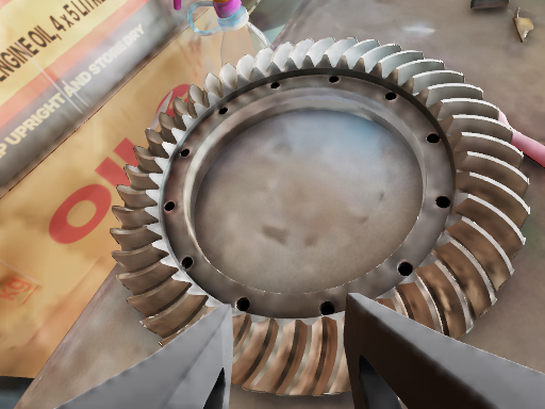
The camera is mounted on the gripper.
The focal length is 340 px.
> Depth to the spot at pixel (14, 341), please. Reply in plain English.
Depth: 458 millimetres.
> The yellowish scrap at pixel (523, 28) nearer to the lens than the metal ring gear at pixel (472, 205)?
No.
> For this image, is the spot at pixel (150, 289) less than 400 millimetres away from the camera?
Yes.
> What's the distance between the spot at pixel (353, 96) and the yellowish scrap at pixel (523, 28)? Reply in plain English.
About 170 millimetres, straight-line.
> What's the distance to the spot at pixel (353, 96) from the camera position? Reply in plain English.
It's 276 millimetres away.
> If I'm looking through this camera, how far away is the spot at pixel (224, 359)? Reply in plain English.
70 millimetres.
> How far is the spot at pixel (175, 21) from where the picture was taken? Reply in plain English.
Depth: 489 millimetres.
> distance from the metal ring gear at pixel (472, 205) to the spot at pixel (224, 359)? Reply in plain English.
About 176 millimetres.
